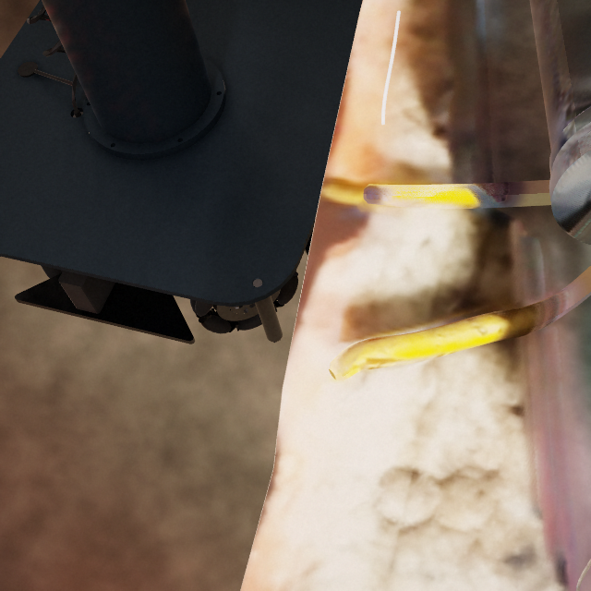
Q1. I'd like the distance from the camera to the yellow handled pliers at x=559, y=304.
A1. Approximately 12.7 in.

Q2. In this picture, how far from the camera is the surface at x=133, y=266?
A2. Approximately 41.5 in.

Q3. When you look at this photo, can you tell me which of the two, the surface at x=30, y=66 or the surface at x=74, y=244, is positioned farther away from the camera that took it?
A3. The surface at x=30, y=66.

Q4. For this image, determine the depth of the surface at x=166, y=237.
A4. Approximately 42.1 in.

